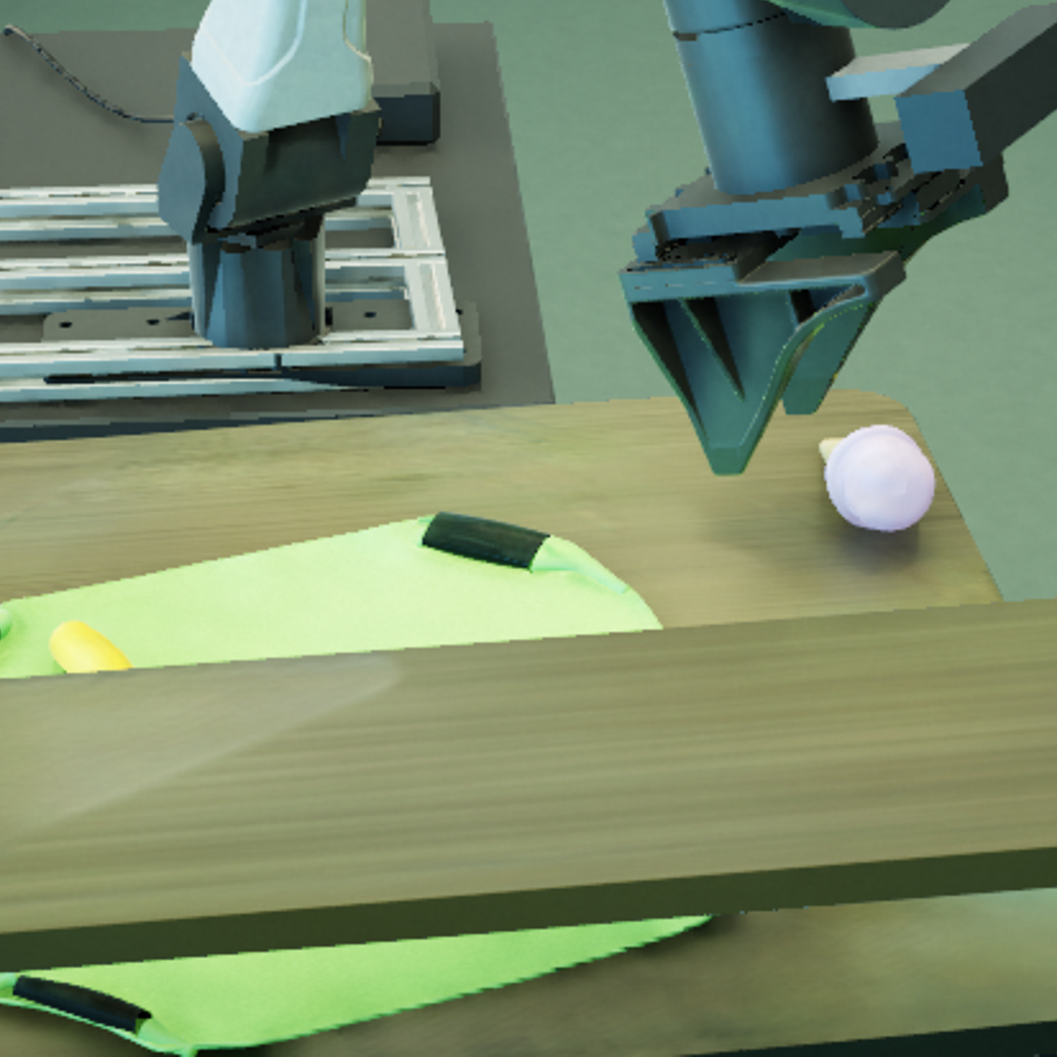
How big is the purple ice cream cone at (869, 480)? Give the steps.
Real size ≈ 4.3 cm
Edges: (829, 489), (931, 468)
Apparent size = √((931 - 829)² + (489 - 468)²) = 104 px
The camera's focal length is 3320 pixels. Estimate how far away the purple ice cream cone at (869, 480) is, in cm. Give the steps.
Depth = focal length · real size / apparent size = 3320 · 4.3 / 104 = 137.3 cm
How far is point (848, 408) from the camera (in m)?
1.411
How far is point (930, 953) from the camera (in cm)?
108.1
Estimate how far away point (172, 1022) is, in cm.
104.1
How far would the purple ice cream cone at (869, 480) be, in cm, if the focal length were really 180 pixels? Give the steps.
Depth = focal length · real size / apparent size = 180 · 4.3 / 104 = 7.4 cm
